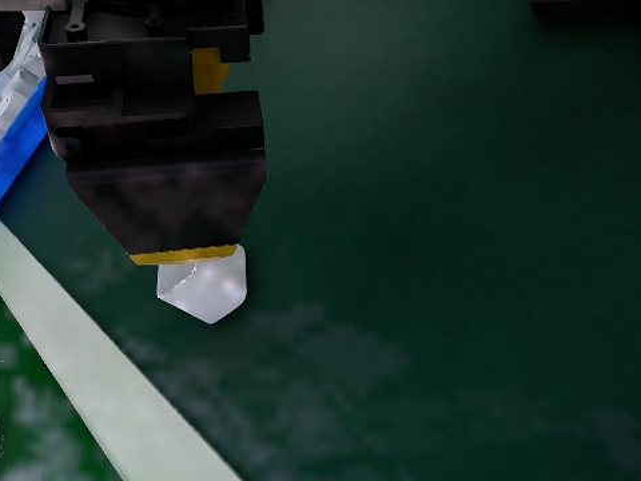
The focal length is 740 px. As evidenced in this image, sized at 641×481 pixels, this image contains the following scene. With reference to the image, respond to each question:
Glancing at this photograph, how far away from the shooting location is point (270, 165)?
0.40 metres

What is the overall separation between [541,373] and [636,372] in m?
0.03

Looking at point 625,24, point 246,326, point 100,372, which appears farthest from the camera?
point 100,372

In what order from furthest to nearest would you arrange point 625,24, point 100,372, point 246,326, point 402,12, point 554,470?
point 100,372 > point 402,12 > point 246,326 > point 625,24 > point 554,470

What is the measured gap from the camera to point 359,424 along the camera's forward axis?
0.870ft

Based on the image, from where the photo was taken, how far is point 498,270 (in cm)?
25.6

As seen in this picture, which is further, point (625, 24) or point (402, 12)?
point (402, 12)

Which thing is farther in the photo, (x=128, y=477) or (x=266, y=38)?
(x=266, y=38)

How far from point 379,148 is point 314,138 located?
5.5cm

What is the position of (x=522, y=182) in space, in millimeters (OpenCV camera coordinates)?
(73, -21, 268)

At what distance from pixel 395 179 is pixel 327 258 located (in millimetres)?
46

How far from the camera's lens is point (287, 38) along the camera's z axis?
46.4 cm

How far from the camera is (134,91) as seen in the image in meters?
0.22

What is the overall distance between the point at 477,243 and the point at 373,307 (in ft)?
0.16

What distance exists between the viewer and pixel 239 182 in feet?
0.75

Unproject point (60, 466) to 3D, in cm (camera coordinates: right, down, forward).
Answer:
(-14.6, 12.7, 41.3)

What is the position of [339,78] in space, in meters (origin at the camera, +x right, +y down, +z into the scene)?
(0.010, -0.087, 0.395)

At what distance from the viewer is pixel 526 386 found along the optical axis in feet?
0.74

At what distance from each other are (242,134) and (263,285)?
13.9cm

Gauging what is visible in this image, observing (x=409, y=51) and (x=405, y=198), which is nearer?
(x=405, y=198)

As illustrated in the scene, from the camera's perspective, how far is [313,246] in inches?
13.29

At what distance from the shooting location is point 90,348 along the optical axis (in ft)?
1.43

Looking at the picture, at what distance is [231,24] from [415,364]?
13.0cm
